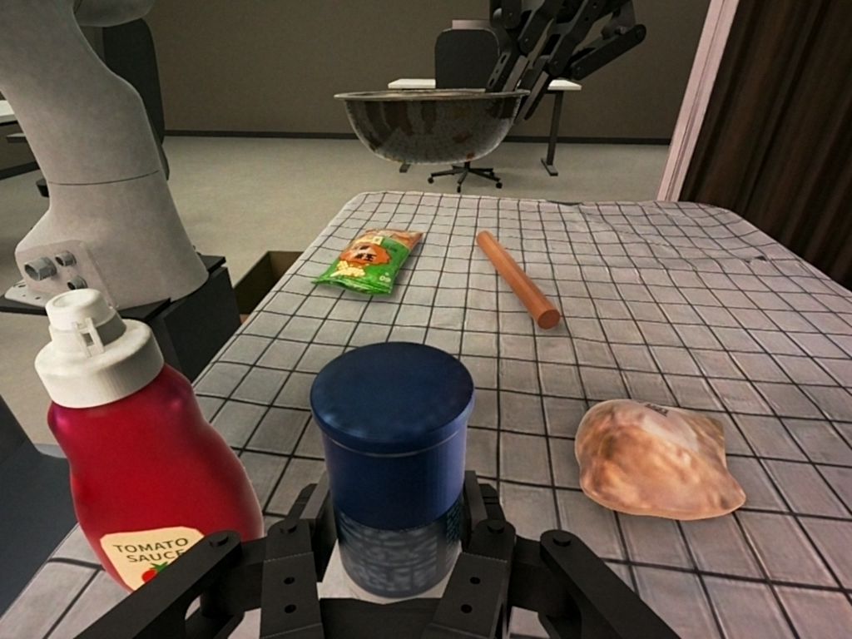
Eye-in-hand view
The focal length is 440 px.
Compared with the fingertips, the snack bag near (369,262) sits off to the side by 6cm left.
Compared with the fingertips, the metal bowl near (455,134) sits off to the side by 3cm right.
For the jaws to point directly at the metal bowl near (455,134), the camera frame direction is up.
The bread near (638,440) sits 29cm from the camera.
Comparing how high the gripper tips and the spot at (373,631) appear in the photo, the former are higher.
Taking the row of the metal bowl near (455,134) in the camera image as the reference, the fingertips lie below it.
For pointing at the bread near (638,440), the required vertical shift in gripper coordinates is down.
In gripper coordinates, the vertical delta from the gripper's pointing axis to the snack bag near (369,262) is 10cm up.
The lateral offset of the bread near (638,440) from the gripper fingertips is 15cm right.
